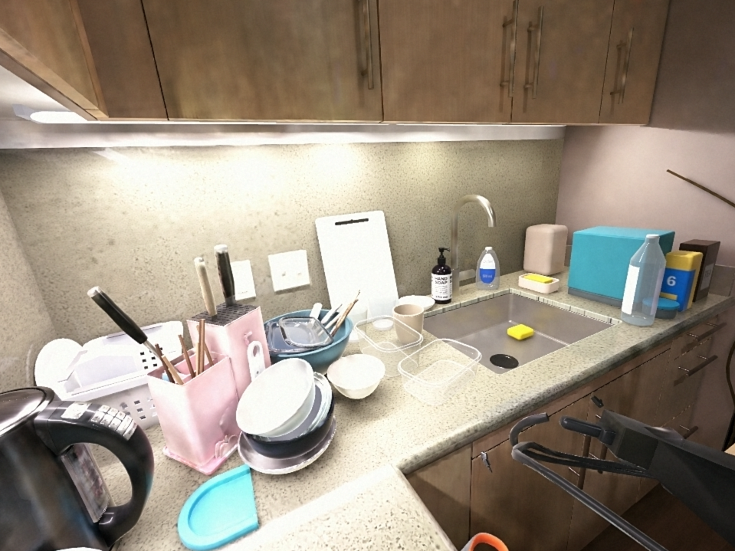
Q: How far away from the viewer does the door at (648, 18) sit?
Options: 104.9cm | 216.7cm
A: 104.9cm
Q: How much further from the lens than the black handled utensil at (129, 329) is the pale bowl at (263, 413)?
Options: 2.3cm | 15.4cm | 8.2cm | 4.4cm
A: 8.2cm
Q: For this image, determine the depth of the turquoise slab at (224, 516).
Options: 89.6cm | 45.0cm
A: 45.0cm
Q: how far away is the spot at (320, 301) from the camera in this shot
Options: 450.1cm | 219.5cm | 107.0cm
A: 107.0cm
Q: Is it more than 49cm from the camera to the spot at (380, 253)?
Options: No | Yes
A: Yes
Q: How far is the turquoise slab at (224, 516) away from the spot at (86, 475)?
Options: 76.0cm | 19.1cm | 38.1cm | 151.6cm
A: 19.1cm
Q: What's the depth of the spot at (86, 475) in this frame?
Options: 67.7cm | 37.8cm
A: 37.8cm
